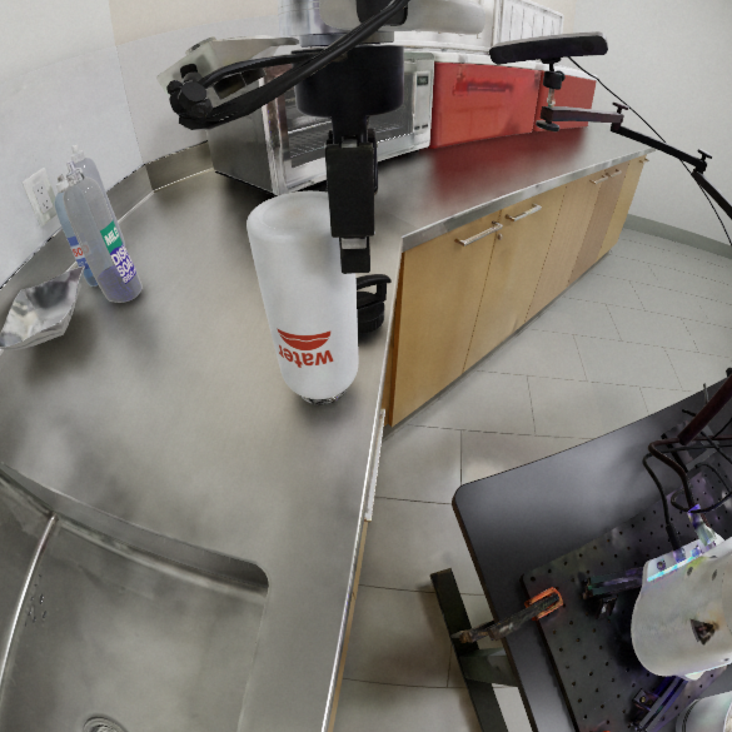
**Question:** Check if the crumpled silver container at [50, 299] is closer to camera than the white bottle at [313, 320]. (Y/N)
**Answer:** N

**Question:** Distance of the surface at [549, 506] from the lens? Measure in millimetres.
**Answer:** 471 millimeters

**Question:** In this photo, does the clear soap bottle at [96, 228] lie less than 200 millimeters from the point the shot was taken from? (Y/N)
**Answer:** N

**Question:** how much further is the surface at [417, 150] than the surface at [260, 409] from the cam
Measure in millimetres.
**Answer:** 613 millimeters

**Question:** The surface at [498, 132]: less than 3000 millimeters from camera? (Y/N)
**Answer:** Y

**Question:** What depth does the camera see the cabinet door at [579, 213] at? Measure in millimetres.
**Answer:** 1363 millimeters

